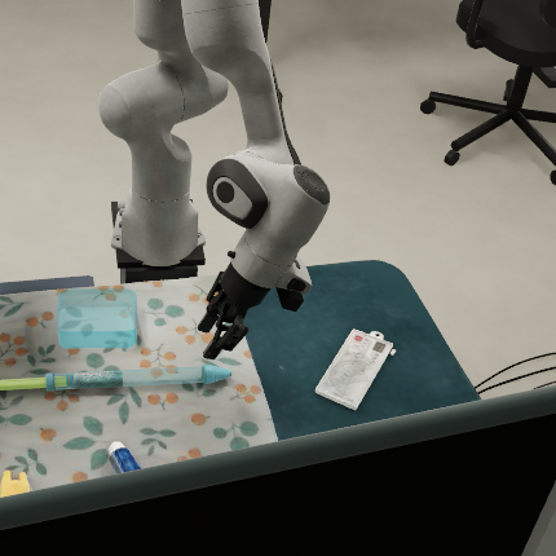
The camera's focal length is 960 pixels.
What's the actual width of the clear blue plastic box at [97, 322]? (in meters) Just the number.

0.14

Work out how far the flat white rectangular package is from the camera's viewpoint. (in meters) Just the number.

1.61

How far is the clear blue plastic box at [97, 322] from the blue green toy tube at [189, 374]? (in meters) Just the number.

0.22

